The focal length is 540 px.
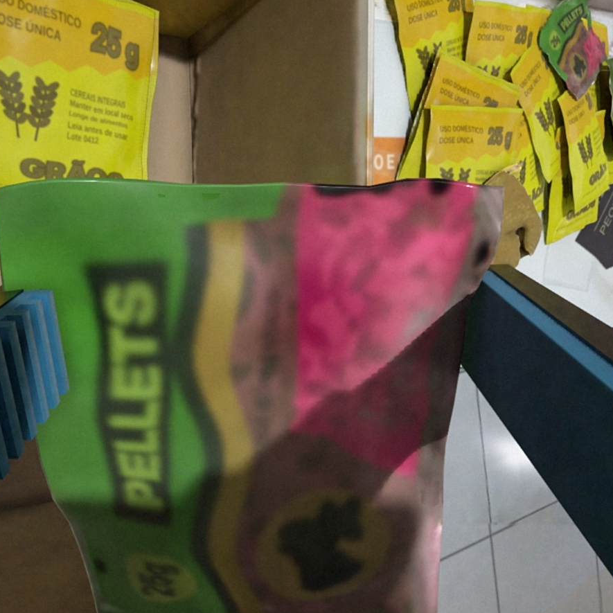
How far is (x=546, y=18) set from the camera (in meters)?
0.479

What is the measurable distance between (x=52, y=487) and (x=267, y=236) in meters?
0.058

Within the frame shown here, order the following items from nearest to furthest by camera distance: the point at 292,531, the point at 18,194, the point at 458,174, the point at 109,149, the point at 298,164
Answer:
the point at 18,194 < the point at 292,531 < the point at 298,164 < the point at 109,149 < the point at 458,174

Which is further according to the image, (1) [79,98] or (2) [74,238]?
(1) [79,98]

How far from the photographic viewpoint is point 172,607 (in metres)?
0.101

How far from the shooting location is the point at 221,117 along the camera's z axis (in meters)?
0.289

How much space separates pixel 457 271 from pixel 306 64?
177mm

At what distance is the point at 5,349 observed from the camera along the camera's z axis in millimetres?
62

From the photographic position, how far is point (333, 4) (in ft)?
0.705

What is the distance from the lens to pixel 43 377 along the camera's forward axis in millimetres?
73

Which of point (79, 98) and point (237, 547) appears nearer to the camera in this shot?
point (237, 547)

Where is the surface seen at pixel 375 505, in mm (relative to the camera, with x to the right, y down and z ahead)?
(12, 34, 92)

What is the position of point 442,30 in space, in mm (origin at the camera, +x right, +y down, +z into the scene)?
(99, -203, 414)

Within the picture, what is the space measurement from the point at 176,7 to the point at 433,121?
20.1cm

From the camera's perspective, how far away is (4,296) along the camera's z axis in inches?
2.77

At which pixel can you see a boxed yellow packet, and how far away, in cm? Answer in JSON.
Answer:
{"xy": [70, 106], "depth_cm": 24.1}

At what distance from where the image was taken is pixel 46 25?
22.8 centimetres

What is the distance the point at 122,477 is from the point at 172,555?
18 mm
